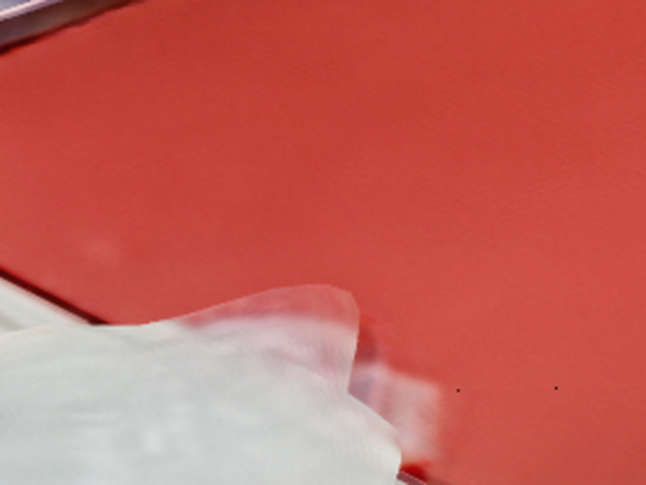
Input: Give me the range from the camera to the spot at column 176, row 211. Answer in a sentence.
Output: Its depth is about 1.24 metres.
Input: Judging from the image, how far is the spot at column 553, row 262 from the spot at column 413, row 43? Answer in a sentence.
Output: It's about 0.13 metres.
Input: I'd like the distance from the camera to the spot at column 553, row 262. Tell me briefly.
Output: Depth: 1.20 metres.
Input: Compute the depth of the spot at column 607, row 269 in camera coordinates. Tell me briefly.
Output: 1.20 metres from the camera.
